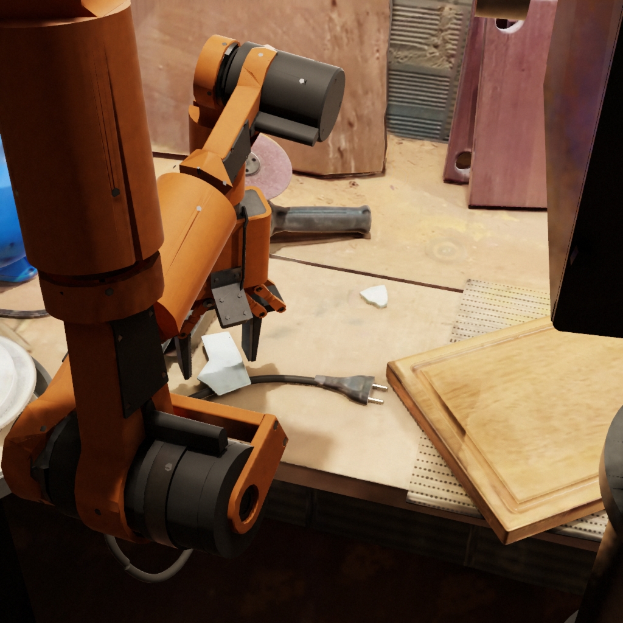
What distance separates the large white shard at 222,376 from the camera? [centimeters] Answer in JSON.
Answer:
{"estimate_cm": 99.5}
Relative to the camera, is the surface at 315,602 nearer than the surface at 518,78? Answer in JSON.
Answer:
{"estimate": false}
Is it the surface at 238,423 or the surface at 255,344 that's closer to the camera? Answer in JSON.
Answer:
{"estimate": "surface at 238,423"}
Work out how far the surface at 213,39 is from the camera's viewpoint. [centimeters] Answer in JSON.
Answer:
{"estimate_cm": 72.6}
Please give distance of the surface at 518,78 from the surface at 180,448. [centimeters] Answer in JSON.
Answer:
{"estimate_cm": 77.5}
